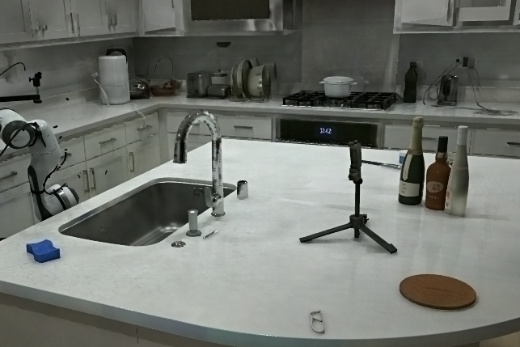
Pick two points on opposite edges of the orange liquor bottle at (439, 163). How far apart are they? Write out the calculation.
Actual span ≈ 26.3 cm
Edge pixels: (432, 210), (444, 136)
Apparent span = sqrt((444 - 432)^2 + (210 - 136)^2) = 75 px
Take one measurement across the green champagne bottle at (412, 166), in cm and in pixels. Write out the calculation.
Actual span ≈ 32.0 cm
Edge pixels: (409, 205), (418, 116)
Apparent span = sqrt((418 - 409)^2 + (205 - 116)^2) = 89 px
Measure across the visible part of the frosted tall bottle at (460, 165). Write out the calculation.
Actual span ≈ 30.8 cm
Edge pixels: (454, 215), (465, 126)
Apparent span = sqrt((465 - 454)^2 + (215 - 126)^2) = 90 px
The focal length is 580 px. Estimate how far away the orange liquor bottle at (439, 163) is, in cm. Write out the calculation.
Distance = focal length * actual span / apparent span = 580 * 26.3 / 75 = 203.4 cm
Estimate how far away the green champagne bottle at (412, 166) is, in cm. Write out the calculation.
Distance = focal length * actual span / apparent span = 580 * 32.0 / 89 = 208.5 cm
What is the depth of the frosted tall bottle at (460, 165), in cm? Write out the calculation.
Distance = focal length * actual span / apparent span = 580 * 30.8 / 90 = 198.5 cm
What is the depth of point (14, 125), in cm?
201.9
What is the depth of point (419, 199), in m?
2.11
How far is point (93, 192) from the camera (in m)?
4.06
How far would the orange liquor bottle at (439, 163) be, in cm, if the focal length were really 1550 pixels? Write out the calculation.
Distance = focal length * actual span / apparent span = 1550 * 26.3 / 75 = 543.5 cm
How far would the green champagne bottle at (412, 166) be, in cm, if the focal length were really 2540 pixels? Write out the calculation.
Distance = focal length * actual span / apparent span = 2540 * 32.0 / 89 = 913.3 cm
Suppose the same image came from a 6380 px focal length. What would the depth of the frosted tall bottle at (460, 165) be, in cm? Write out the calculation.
Distance = focal length * actual span / apparent span = 6380 * 30.8 / 90 = 2183.4 cm
